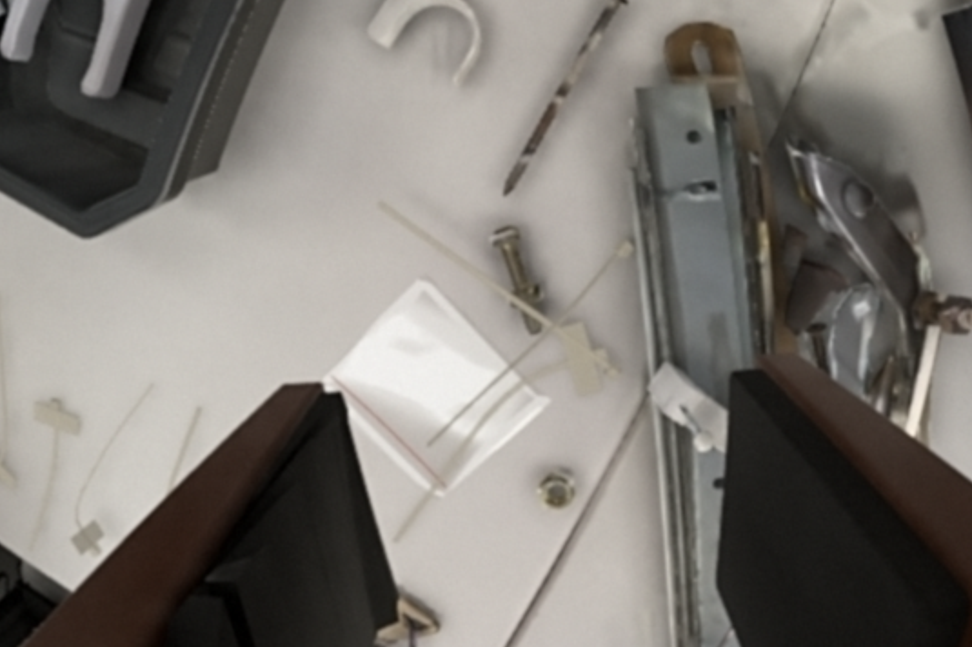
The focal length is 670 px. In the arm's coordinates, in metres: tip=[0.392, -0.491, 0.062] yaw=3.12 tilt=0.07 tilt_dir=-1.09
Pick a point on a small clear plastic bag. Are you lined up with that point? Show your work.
Small clear plastic bag: at (411, 395)
Where the gripper would land: (544, 267)
Offset right in the image: about -0.048 m
Offset up in the image: about -0.041 m
Image right, in the arm's axes = (cos(yaw), sin(yaw)) = (cos(3.12), sin(3.12)) = (-1.000, 0.022)
Image up, in the arm's axes = (-sin(yaw), cos(yaw)) = (-0.022, -1.000)
Move = offset right * image right + offset up * image up = -0.048 * (-1.000, 0.022) + (-0.041) * (-0.022, -1.000) = (0.049, 0.040) m
Target = tip + move = (0.392, -0.491) + (0.049, 0.040) = (0.441, -0.451) m
Distance to move = sqrt(0.049^2 + 0.040^2) = 0.063 m
Lined up (within 0.02 m)? 0.063 >= 0.02, so no
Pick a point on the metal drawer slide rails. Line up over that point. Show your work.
Metal drawer slide rails: at (673, 128)
Where the gripper would land: (544, 267)
Offset right in the image: about 0.041 m
Offset up in the image: about 0.043 m
Image right, in the arm's axes = (cos(yaw), sin(yaw)) = (cos(3.12), sin(3.12)) = (-1.000, 0.022)
Image up, in the arm's axes = (-sin(yaw), cos(yaw)) = (-0.022, -1.000)
Move = offset right * image right + offset up * image up = 0.041 * (-1.000, 0.022) + 0.043 * (-0.022, -1.000) = (-0.042, -0.042) m
Target = tip + move = (0.392, -0.491) + (-0.042, -0.042) = (0.350, -0.533) m
Distance to move = sqrt((-0.042)^2 + (-0.042)^2) = 0.059 m
Lined up before the move (within 0.02 m)? 0.059 >= 0.02, so no
